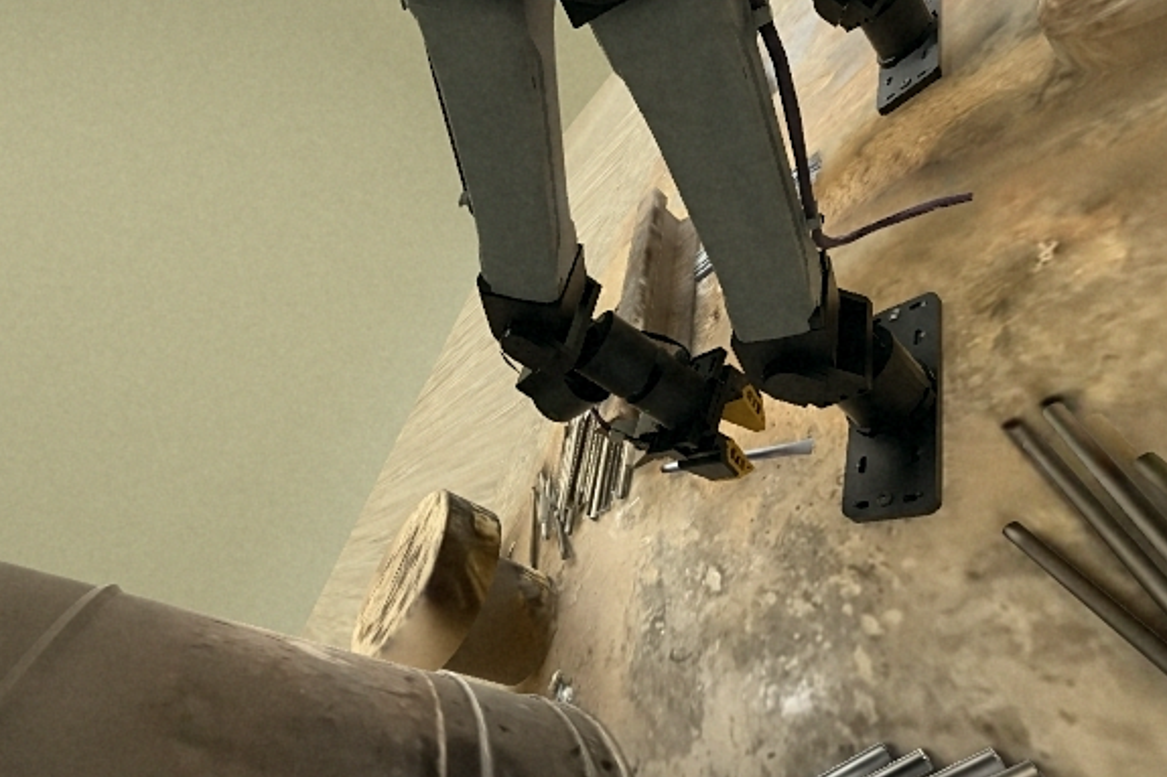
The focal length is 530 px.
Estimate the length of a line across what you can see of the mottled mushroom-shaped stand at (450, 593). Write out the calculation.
True span ≈ 24.5 cm
Edge pixels: (381, 562), (550, 638)
Apparent span = √((550 − 381)² + (638 − 562)²) = 185 px
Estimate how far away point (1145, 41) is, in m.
0.392
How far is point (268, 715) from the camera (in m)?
0.323
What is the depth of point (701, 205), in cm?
28.2
